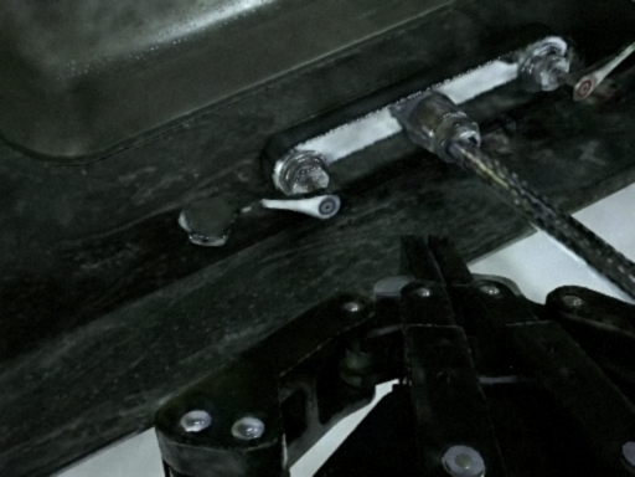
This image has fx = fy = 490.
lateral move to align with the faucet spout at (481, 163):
64 mm right
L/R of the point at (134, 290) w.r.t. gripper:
left
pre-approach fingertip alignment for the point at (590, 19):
179 mm right, then 79 mm up
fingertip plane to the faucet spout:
149 mm
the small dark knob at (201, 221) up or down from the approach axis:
down
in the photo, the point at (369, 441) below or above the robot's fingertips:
below
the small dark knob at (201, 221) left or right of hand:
left
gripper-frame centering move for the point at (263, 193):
81 mm left, then 42 mm down
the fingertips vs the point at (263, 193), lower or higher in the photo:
lower
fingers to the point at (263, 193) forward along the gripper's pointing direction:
202 mm
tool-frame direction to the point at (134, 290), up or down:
down
